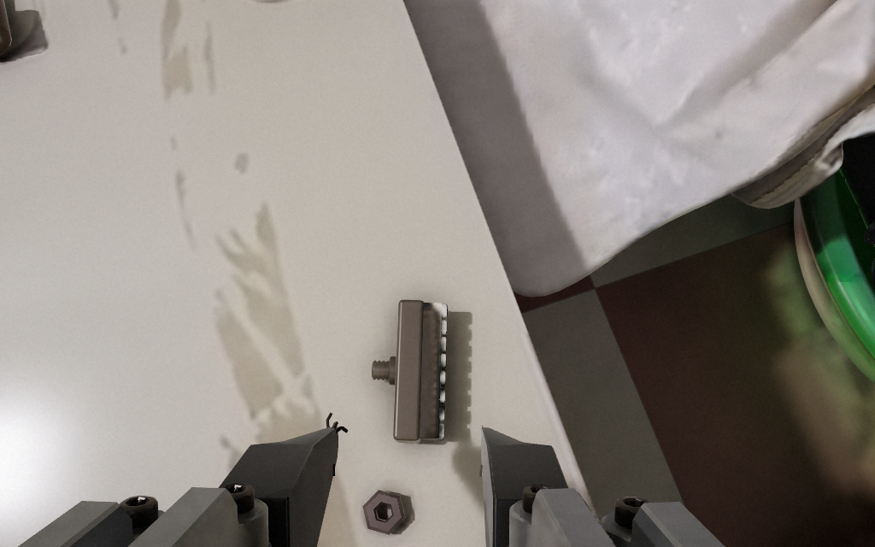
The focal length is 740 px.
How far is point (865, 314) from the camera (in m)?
0.456
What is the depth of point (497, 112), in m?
0.318
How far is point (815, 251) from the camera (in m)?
0.475
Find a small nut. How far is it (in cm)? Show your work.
Location: (374, 521)
Opposite edges: (367, 528), (400, 495)
Span in the image = √((400 - 367)² + (528 - 495)²) = 47 px
Physical span ≈ 1.3 cm
Depth = focal length · physical span / span in the image = 740 · 1.3 / 47 = 20.5 cm
